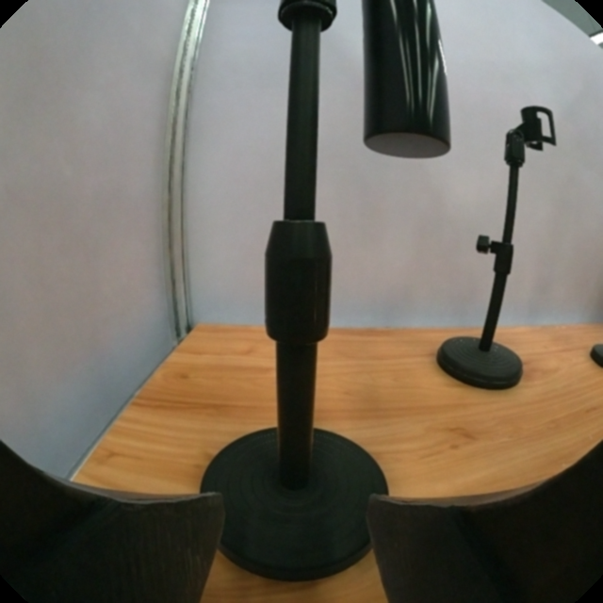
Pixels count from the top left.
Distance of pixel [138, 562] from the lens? 28 millimeters
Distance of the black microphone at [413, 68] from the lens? 69 millimeters
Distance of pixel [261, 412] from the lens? 221 millimeters
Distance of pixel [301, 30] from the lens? 70 millimeters
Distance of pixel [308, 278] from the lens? 90 millimeters
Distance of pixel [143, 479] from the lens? 136 millimeters
